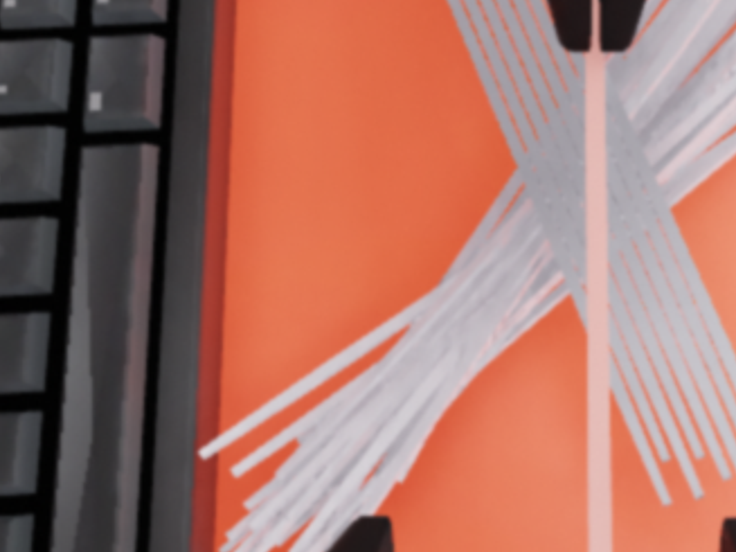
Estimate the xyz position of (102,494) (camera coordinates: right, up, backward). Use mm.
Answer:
(-46, -38, -226)

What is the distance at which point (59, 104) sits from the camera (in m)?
0.25

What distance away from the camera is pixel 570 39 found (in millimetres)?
136

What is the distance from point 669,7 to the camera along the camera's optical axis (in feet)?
0.77

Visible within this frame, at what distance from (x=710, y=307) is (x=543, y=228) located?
0.03 metres

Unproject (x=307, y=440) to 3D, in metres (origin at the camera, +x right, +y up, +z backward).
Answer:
(-0.011, -0.029, -0.222)

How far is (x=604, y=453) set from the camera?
0.393ft

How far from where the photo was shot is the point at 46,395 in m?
0.23

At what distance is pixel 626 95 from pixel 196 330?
0.300ft

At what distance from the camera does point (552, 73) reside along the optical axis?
226 millimetres

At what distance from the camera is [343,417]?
222 millimetres

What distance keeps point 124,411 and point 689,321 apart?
0.10 meters

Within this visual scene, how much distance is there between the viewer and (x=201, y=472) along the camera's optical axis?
233mm

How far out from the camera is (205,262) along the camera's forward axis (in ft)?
0.79

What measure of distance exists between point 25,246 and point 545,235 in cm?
9.7

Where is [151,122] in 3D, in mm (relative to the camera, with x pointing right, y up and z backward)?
(-42, 30, -245)

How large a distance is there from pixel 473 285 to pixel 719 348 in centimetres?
5.1

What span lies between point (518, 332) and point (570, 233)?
27 millimetres
